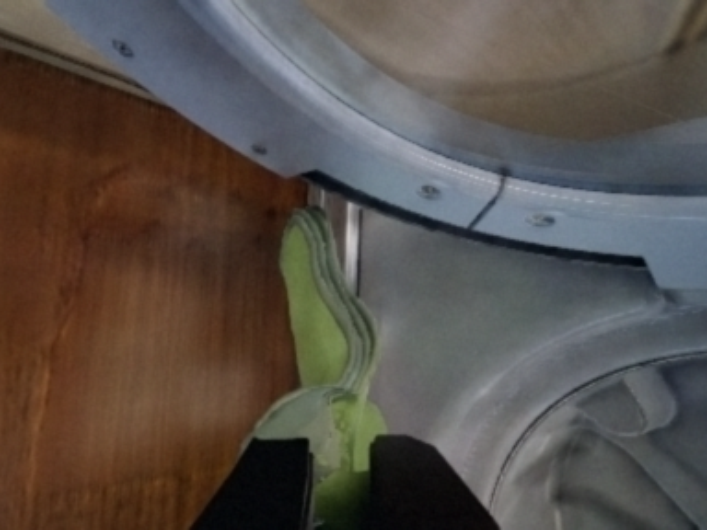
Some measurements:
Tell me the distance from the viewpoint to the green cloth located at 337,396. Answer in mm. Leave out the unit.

81

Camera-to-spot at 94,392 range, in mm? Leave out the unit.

169

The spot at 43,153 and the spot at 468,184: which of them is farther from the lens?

spot at 43,153

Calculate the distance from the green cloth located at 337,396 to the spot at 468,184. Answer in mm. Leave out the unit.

63

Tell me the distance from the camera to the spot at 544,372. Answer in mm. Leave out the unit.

186

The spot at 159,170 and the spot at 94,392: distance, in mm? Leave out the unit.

104

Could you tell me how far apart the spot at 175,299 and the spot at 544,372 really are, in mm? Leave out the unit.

178

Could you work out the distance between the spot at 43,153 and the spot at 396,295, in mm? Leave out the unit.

169

